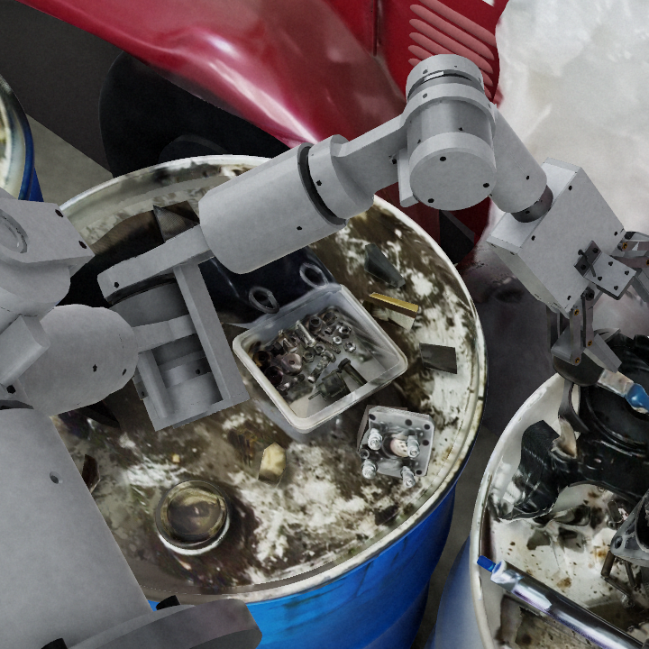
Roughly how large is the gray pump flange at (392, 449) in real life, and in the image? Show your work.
True span: about 7.4 cm
Opposite edges: (388, 476), (400, 407)
Span in the image = sqrt((400 - 388)^2 + (476 - 407)^2) = 70 px
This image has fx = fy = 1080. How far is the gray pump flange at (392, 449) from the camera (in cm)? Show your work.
Depth = focal length * true span / span in the image = 1080 * 7.4 / 70 = 114.2 cm
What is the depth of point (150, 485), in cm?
112.6
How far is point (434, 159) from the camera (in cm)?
72.0
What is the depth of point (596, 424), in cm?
111.4
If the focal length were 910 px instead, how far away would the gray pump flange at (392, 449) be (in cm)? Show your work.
Depth = focal length * true span / span in the image = 910 * 7.4 / 70 = 96.2 cm
